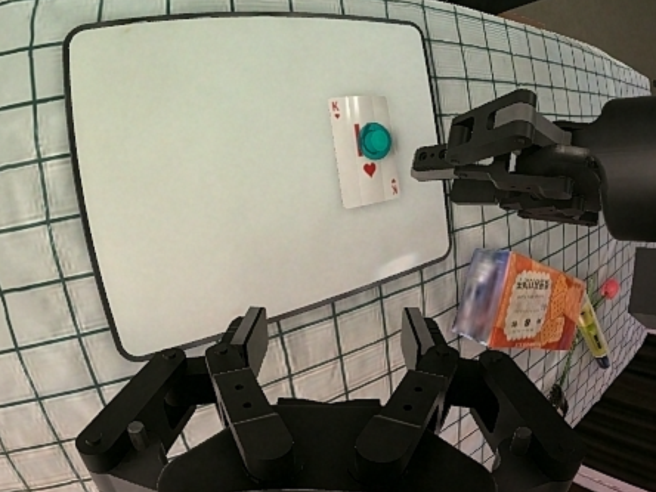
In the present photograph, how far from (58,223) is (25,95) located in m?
0.09

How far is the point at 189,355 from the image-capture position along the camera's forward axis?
10.31 inches

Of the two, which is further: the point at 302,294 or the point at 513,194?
the point at 302,294

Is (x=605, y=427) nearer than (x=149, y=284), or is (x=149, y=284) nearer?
(x=149, y=284)

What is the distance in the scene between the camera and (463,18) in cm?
35.0

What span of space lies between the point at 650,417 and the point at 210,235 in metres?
1.26

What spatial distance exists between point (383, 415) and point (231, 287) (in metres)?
0.19

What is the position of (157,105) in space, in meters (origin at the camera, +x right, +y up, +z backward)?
(-0.111, 0.088, -0.224)

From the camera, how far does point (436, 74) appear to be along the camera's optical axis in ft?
1.11

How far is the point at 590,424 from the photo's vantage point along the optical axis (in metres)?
0.92

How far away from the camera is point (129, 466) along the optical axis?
0.09m

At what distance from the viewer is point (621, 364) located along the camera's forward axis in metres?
0.73

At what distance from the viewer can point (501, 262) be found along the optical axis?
13.94 inches

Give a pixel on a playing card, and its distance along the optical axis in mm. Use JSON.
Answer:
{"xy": [362, 175], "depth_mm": 301}

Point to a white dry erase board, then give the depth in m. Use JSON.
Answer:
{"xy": [214, 228], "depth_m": 0.254}

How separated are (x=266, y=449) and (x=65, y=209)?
0.694ft

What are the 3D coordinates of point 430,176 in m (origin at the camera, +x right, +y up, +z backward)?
(0.064, 0.043, -0.235)

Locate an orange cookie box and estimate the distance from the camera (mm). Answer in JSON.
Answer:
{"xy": [494, 305], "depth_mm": 352}

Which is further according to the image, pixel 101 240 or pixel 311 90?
pixel 311 90

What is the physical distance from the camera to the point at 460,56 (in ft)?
1.16
